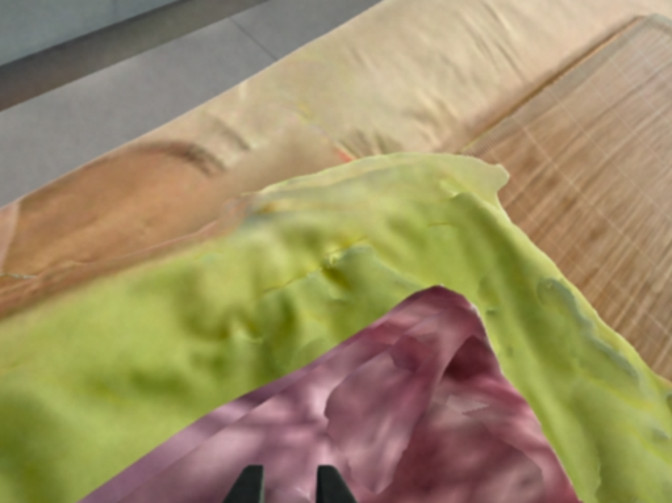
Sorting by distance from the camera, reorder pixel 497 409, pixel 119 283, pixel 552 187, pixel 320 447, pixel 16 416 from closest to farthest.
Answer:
pixel 320 447, pixel 497 409, pixel 16 416, pixel 119 283, pixel 552 187

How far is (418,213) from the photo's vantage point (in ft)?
0.920

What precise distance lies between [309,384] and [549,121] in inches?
18.31

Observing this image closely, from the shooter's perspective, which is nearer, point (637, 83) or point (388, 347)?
point (388, 347)

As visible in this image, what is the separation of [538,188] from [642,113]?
0.188 meters

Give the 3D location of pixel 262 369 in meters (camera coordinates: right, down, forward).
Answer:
(-0.029, 0.047, 0.236)

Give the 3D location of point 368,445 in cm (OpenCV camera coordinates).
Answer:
(0.7, 4.4, 13.4)

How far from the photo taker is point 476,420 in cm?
14.2

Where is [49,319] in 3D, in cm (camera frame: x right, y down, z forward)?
(-10.9, 2.6, 22.0)

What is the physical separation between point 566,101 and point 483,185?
27.3cm

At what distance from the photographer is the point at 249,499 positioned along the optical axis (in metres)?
0.087

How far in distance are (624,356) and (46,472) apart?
0.247 meters

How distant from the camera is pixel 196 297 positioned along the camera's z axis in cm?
24.2

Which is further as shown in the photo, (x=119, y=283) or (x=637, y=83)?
(x=637, y=83)

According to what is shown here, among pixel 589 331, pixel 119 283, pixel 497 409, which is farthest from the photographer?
pixel 589 331

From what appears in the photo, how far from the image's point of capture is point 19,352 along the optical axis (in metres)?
0.208

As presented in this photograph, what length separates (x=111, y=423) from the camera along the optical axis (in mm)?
205

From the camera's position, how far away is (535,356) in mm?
267

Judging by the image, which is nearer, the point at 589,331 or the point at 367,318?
the point at 367,318

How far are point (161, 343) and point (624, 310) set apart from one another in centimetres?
37.1

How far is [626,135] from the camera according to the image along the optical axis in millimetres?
570

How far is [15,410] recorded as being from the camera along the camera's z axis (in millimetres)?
197

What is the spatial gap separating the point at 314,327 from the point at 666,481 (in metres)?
0.169
